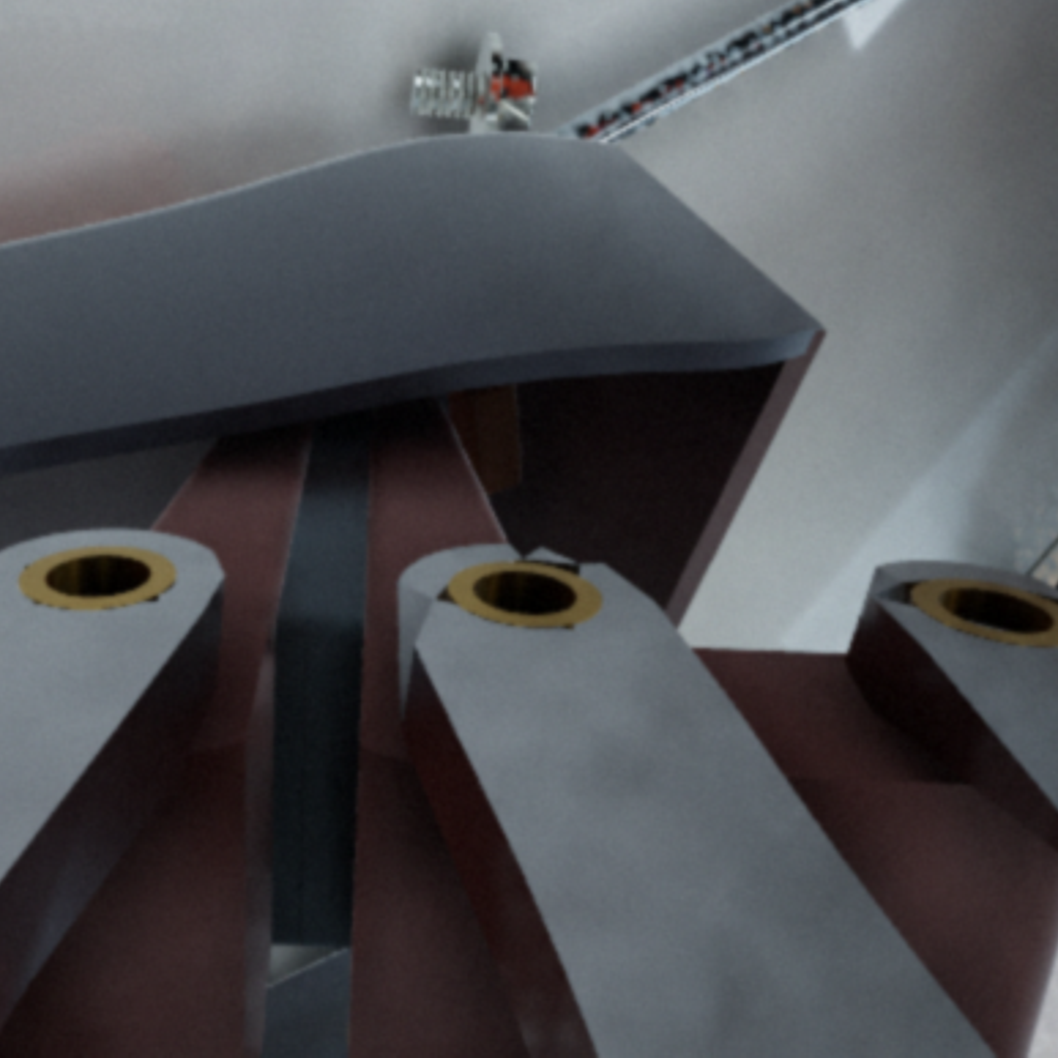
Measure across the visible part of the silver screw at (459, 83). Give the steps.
Real size: about 1.5 cm
Edge pixels: (412, 83), (535, 83)
Apparent size = 535 - 412 = 123 px
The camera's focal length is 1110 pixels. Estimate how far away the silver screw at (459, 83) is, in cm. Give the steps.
Depth = focal length * real size / apparent size = 1110 * 1.5 / 123 = 13.5 cm
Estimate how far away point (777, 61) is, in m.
0.17
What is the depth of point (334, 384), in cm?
7.1
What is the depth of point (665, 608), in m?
0.09
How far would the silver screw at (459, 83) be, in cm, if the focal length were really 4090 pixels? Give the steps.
Depth = focal length * real size / apparent size = 4090 * 1.5 / 123 = 49.9 cm
